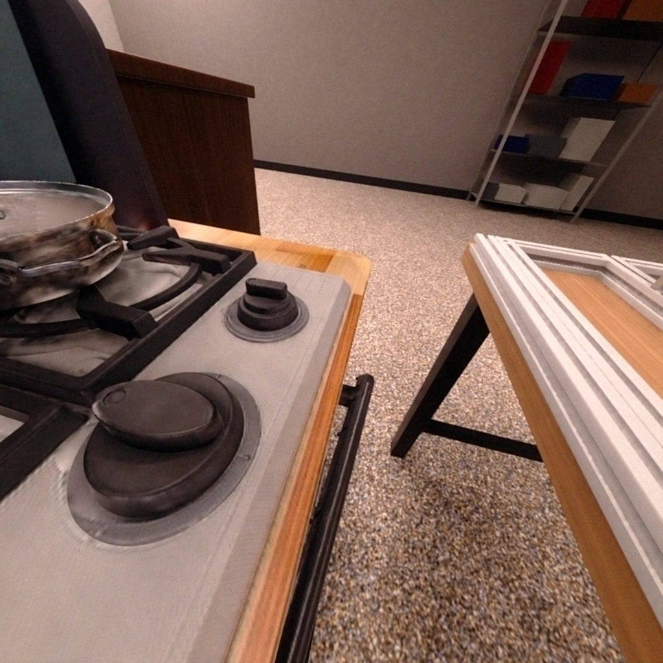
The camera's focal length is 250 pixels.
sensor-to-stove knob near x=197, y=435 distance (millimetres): 72
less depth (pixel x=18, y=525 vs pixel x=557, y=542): pixel x=18, y=525
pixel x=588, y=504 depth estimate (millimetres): 107
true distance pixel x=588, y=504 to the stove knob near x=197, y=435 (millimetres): 162
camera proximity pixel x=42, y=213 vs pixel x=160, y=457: pixel x=160, y=457
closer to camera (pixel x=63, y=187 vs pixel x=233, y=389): pixel x=233, y=389
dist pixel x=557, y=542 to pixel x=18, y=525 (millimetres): 829
